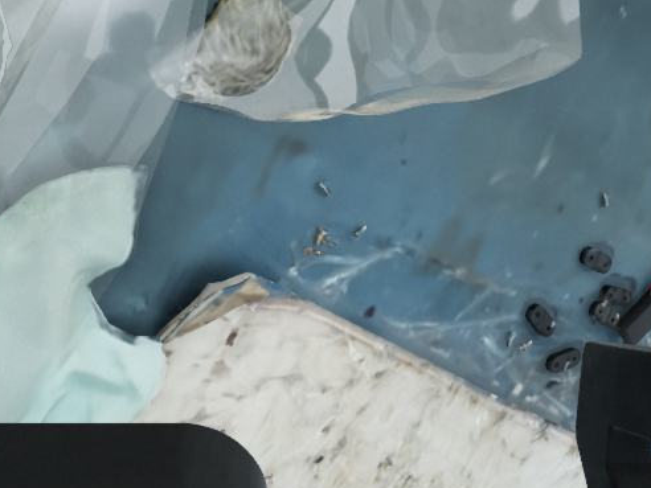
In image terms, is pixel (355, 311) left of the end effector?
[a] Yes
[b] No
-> [b] No
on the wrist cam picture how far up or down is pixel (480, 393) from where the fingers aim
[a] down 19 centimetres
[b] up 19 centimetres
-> [a] down 19 centimetres
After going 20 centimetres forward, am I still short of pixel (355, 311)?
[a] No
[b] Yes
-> [b] Yes
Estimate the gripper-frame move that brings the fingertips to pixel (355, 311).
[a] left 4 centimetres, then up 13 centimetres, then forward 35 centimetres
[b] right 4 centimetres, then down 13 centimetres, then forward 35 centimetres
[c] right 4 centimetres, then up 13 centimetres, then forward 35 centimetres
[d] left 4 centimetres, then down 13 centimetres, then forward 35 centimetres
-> [b] right 4 centimetres, then down 13 centimetres, then forward 35 centimetres
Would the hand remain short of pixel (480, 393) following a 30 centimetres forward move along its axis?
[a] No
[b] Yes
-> [b] Yes
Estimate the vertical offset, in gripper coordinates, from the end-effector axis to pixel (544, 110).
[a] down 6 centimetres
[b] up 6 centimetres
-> [a] down 6 centimetres
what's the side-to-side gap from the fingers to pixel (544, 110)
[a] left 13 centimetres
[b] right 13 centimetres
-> [b] right 13 centimetres
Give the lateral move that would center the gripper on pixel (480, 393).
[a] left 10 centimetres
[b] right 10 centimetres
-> [b] right 10 centimetres
